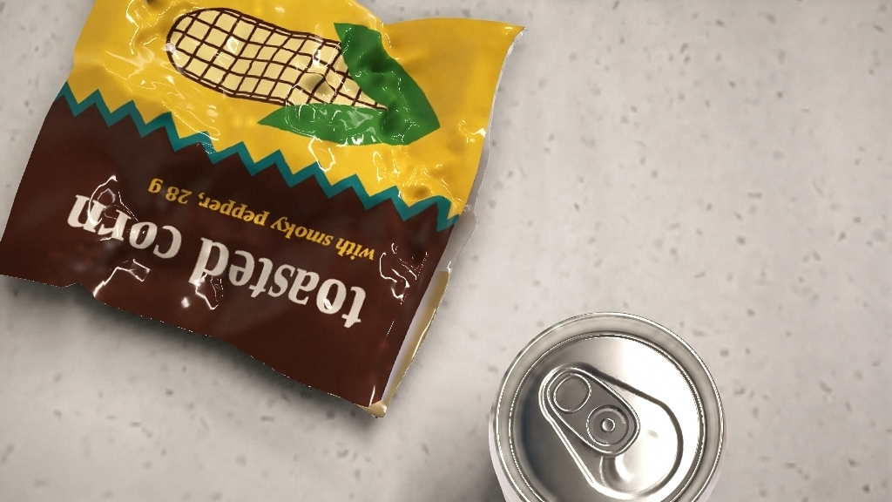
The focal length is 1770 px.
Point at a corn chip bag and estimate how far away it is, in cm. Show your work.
Position in the image: (148, 180)
Endpoints: (68, 76), (473, 231)
Span in the image = sqrt((473 - 68)^2 + (231 - 76)^2) = 434 px
Actual span ≈ 13.0 cm
Distance from the camera = focal length * actual span / span in the image = 1770 * 13.0 / 434 = 53.0 cm
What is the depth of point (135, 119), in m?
0.52
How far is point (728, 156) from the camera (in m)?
0.54
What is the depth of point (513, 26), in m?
0.52
